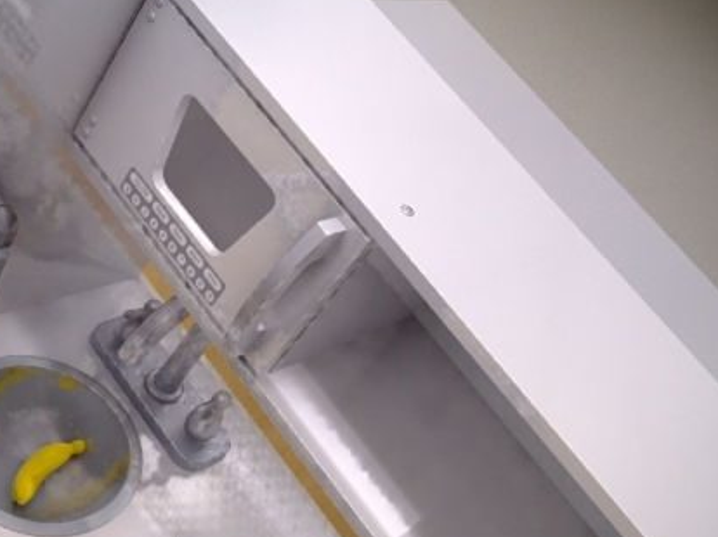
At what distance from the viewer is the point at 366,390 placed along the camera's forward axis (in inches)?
28.60

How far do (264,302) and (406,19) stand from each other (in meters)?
1.136

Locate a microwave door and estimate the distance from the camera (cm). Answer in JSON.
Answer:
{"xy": [252, 201], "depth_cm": 66.0}

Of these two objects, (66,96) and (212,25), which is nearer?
(212,25)

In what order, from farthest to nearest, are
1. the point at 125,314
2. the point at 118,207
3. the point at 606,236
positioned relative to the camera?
1. the point at 606,236
2. the point at 125,314
3. the point at 118,207

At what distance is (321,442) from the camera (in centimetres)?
67.0

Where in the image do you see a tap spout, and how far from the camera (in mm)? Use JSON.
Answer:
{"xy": [160, 328], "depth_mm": 750}

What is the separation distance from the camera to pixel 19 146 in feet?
2.328

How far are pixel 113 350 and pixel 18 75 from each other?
311mm

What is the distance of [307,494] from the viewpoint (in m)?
1.572

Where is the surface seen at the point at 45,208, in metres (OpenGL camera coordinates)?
(-0.230, 0.044, -0.792)

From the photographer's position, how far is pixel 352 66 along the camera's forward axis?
27.50 inches

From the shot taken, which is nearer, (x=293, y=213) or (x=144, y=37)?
(x=293, y=213)

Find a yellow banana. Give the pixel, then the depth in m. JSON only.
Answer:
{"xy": [39, 461], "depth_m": 0.853}

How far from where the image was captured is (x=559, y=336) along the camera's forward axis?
61.5 centimetres

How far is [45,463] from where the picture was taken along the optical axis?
855 mm

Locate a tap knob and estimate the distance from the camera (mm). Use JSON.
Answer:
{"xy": [212, 411], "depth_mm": 862}

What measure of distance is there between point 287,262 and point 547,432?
17.2 cm

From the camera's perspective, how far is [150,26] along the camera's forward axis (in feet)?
2.197

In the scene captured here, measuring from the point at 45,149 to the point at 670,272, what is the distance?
1.091 meters

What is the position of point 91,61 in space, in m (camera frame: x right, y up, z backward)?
(-0.170, 0.132, -0.686)
